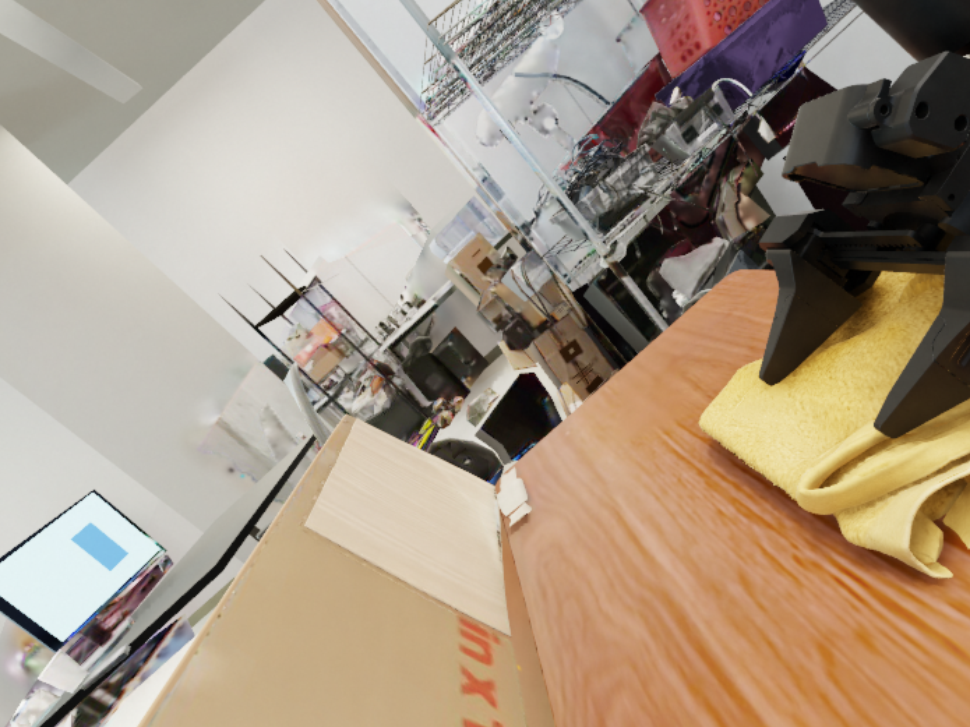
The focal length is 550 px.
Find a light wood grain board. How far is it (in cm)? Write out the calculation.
Pixel: (415, 493)
Edge pixels: (329, 474), (502, 561)
Apparent span = sqrt((502 - 329)**2 + (561 - 474)**2) = 194 px
Actual span ~ 14.9 cm
Depth = focal length * actual span / apparent span = 550 * 14.9 / 194 = 42.2 cm
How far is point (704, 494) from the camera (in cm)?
33.1
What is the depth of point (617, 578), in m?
0.325
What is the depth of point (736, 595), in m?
0.260
